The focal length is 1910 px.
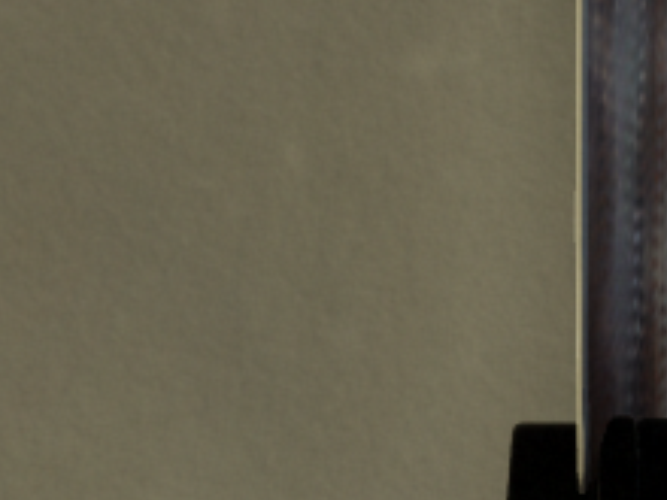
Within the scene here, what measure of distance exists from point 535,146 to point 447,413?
0.020 m

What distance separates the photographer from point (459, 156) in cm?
13.6

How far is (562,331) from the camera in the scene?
14.1cm

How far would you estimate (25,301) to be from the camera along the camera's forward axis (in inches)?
5.02

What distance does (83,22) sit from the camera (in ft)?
0.412

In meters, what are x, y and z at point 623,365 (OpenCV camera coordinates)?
(0.016, 0.006, 0.104)

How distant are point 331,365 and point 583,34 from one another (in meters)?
0.046

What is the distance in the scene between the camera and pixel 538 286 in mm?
139

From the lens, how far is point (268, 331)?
0.133m

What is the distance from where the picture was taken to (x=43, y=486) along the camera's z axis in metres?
0.130

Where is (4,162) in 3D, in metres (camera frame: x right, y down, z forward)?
(-0.021, -0.006, 0.126)

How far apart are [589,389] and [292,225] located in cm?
3.9

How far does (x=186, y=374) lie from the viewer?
0.132 meters

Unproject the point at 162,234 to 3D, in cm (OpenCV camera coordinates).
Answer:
(-1.1, -0.1, 12.9)

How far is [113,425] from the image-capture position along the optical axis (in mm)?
131
